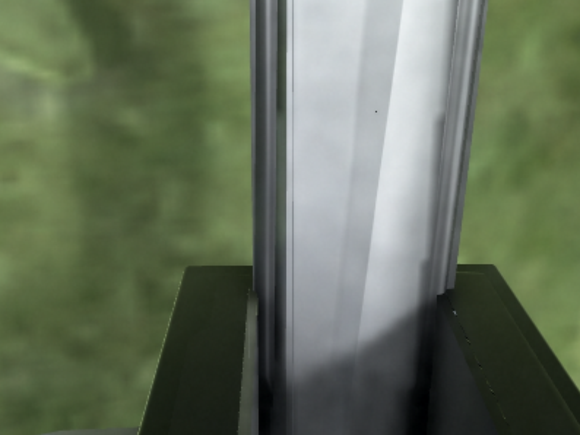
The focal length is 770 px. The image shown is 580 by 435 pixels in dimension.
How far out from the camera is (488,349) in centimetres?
6.5

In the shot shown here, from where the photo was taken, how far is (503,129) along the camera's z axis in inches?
5.34

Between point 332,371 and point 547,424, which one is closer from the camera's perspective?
point 547,424

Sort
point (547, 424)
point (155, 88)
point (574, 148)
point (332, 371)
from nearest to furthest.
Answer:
point (547, 424), point (332, 371), point (155, 88), point (574, 148)

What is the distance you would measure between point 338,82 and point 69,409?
3.60 inches

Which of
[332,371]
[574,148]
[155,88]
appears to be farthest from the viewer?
[574,148]

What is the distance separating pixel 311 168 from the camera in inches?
2.72

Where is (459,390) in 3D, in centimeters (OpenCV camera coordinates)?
(1.4, 1.5, 6.6)

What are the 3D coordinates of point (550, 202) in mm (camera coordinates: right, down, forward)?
(48, -3, 143)

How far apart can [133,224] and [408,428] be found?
63 millimetres

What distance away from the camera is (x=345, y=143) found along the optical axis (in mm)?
68

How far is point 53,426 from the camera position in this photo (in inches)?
5.29

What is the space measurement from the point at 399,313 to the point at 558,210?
3.14 inches

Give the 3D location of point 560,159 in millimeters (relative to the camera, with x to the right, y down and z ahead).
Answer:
(49, -10, 140)

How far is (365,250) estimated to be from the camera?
72 millimetres

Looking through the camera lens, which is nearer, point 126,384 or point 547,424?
point 547,424

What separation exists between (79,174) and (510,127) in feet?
0.242

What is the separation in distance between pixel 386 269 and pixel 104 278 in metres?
0.068

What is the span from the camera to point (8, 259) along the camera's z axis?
0.123m

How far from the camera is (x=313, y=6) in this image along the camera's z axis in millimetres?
65

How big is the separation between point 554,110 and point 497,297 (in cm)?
7.2

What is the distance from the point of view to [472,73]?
0.069 meters
